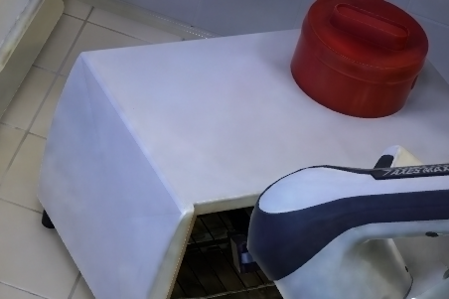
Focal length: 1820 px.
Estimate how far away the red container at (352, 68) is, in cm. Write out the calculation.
True span ≈ 11.7 cm
Edges: (299, 38), (419, 73)
Span in the image = √((419 - 299)² + (73 - 38)²) = 125 px
Depth = focal length · true span / span in the image = 1820 · 11.7 / 125 = 170.4 cm
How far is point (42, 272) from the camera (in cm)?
175.3
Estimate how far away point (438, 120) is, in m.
1.737
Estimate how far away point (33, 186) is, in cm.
184.2
